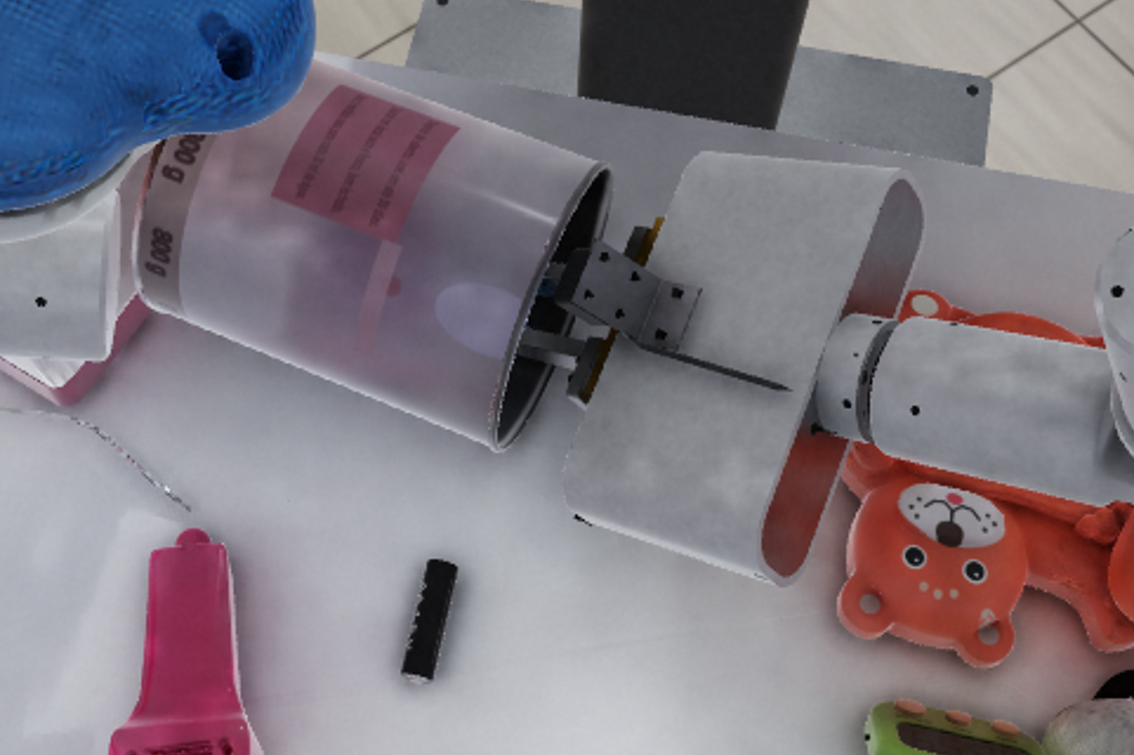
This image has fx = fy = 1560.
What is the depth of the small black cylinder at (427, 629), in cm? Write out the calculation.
Actual size: about 5.0 cm
Edges: (416, 681), (443, 561)
Apparent size = sqrt((443 - 416)^2 + (681 - 561)^2) = 123 px
Depth = focal length * actual size / apparent size = 1560 * 5.0 / 123 = 63.4 cm
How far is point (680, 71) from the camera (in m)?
1.028
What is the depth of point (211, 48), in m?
0.218
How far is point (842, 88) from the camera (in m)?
1.530
